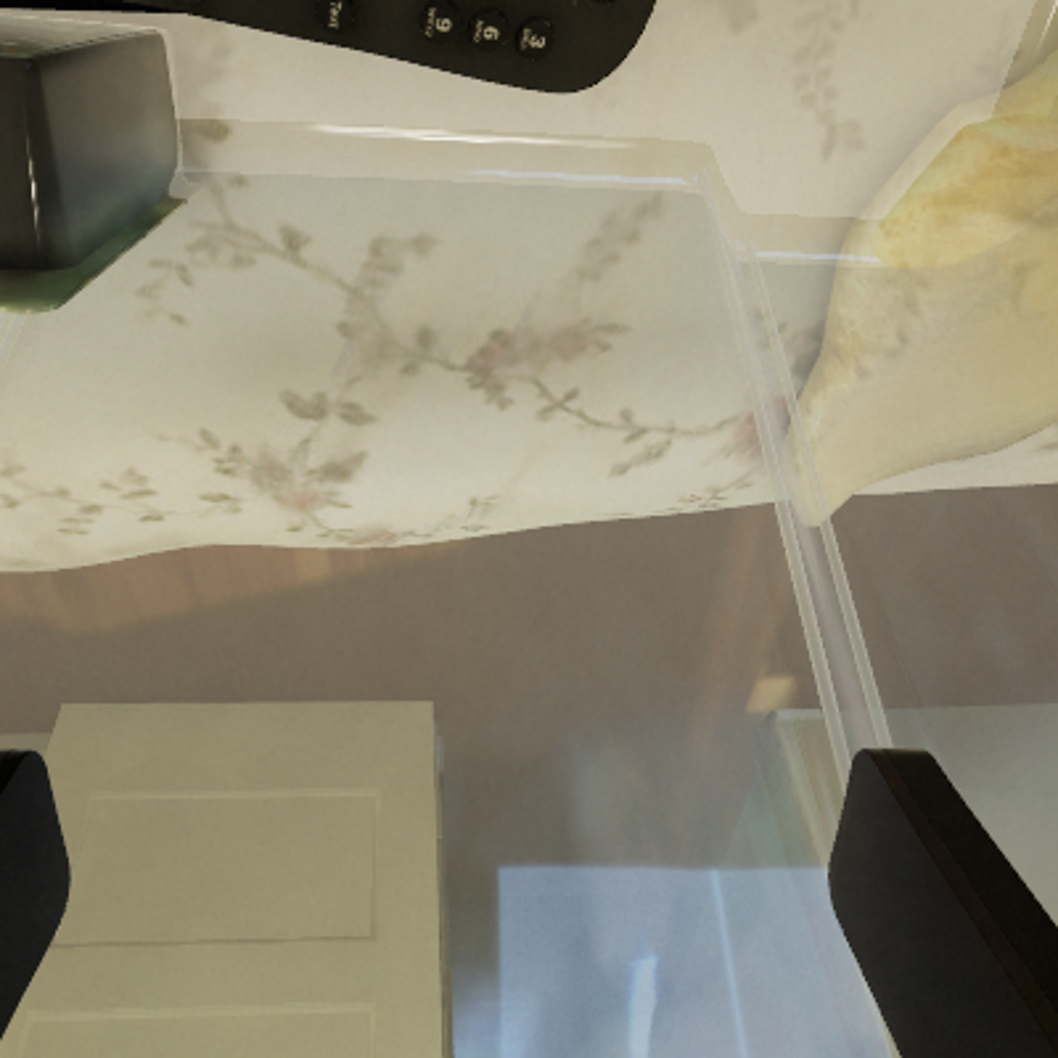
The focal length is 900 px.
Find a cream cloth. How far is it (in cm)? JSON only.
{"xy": [1003, 170], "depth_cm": 23.1}
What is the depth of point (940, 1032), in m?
0.078
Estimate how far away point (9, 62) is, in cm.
16.2
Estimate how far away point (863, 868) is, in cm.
9.2
